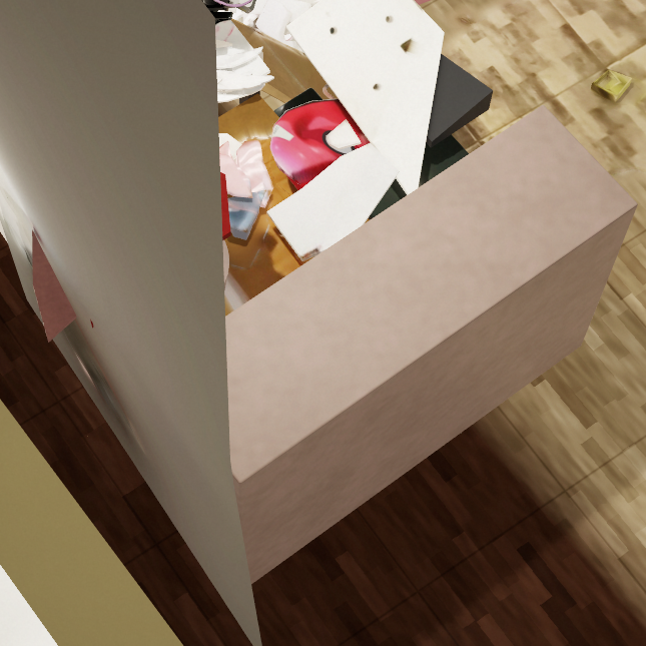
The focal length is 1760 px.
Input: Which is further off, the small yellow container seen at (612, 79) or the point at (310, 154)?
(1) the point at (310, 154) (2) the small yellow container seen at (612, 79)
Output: 2
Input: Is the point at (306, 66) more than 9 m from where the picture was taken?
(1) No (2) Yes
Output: 1
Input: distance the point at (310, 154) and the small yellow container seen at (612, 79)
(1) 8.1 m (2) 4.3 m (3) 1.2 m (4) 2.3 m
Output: 3
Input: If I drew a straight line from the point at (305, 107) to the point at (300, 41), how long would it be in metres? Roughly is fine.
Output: 0.2 m
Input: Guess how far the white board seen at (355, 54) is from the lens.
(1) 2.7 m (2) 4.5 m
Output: 2
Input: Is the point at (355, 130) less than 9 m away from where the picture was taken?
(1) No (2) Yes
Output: 2
